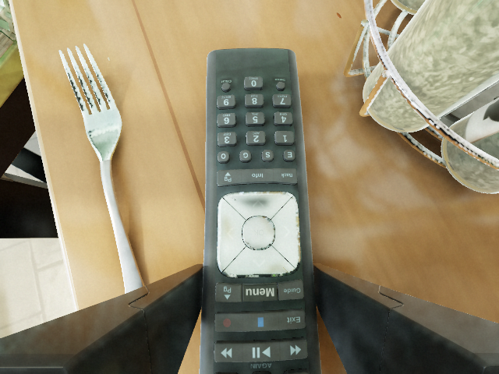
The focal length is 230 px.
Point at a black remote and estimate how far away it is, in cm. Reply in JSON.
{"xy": [266, 275], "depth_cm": 9.2}
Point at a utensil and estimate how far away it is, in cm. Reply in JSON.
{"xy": [106, 140], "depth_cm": 14.2}
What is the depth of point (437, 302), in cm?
12.5
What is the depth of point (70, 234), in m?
0.134
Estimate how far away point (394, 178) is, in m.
0.139
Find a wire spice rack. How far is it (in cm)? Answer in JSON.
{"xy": [439, 125], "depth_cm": 9.6}
